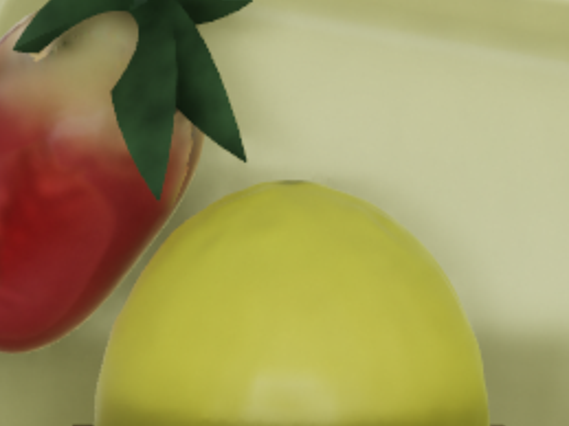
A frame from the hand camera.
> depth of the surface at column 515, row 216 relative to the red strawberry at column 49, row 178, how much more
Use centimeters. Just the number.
4.4
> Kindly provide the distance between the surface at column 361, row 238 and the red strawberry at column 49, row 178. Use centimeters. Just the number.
5.5
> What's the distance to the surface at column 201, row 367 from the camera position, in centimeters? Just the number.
15.6
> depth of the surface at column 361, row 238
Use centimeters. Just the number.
16.5
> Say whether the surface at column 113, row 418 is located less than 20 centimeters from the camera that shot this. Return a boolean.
true
